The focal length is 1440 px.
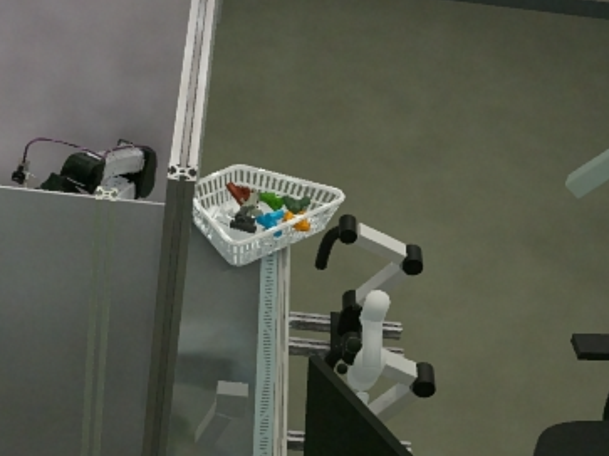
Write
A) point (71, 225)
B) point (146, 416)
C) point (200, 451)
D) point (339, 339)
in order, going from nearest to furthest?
1. point (71, 225)
2. point (146, 416)
3. point (200, 451)
4. point (339, 339)

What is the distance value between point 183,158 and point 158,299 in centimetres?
22.1

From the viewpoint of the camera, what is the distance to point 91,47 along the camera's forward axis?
3343 millimetres

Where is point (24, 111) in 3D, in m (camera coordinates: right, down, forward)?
(-0.669, -0.278, 3.450)

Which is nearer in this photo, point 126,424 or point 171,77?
point 126,424

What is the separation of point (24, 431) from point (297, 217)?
1265 mm

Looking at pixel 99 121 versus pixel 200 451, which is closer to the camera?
pixel 200 451

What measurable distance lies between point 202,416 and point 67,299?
904mm

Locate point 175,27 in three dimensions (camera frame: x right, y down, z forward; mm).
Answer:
(-296, -460, 3310)

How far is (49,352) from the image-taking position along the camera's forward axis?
2.262m

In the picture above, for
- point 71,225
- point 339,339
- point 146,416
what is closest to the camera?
point 71,225

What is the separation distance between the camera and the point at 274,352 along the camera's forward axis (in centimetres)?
322.8

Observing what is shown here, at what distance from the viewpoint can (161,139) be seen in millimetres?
3497

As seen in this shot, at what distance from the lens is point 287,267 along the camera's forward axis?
348.7cm

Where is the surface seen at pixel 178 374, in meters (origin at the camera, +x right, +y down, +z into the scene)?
(-0.274, 0.320, 3.131)

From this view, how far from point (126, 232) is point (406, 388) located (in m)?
0.945

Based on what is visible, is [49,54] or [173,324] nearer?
[173,324]

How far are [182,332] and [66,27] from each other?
0.750 meters

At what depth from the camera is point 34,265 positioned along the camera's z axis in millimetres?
2155

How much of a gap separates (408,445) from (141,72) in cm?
107.4

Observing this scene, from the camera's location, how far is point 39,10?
3.286 meters

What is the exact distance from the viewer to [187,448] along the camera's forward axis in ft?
9.709

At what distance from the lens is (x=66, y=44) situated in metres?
3.338
